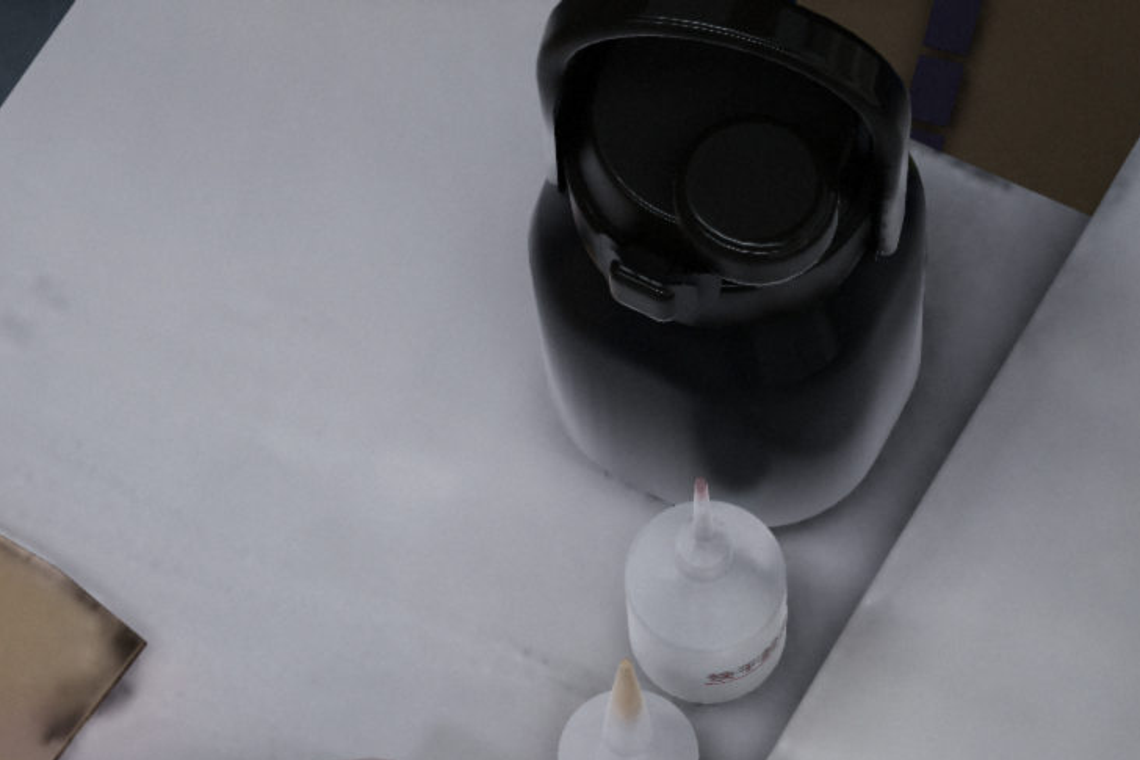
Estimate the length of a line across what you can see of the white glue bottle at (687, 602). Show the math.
Actual span ≈ 4.6 cm
Edges: (626, 607), (787, 596)
Span in pixels = sqrt((787 - 626)^2 + (607 - 596)^2) = 161 px
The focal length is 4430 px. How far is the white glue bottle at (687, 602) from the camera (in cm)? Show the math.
Distance = focal length * actual span / span in pixels = 4430 * 4.6 / 161 = 126.6 cm
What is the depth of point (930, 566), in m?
1.29
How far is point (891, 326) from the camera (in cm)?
124.5
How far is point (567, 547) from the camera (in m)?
1.32
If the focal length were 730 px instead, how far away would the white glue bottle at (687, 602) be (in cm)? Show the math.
Distance = focal length * actual span / span in pixels = 730 * 4.6 / 161 = 20.9 cm
